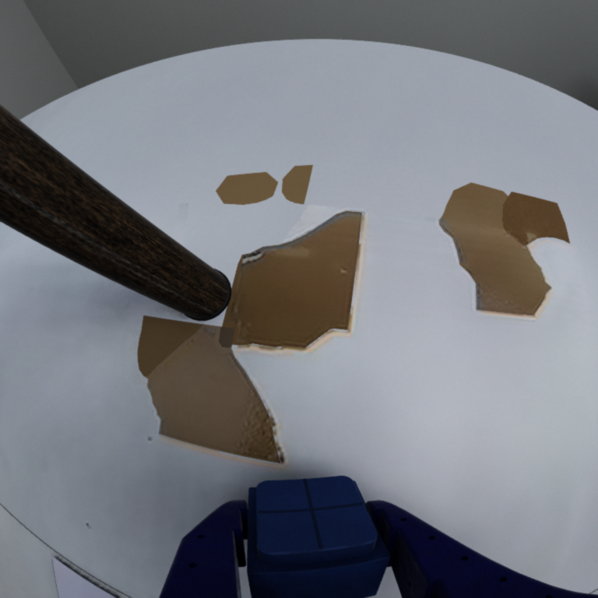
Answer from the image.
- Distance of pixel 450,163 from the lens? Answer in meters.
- 0.137 m
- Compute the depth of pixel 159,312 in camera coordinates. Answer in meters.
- 0.122 m
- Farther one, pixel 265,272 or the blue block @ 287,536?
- pixel 265,272
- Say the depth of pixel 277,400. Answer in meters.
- 0.106 m
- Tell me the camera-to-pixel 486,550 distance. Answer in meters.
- 0.075 m
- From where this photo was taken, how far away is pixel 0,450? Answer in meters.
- 0.103 m
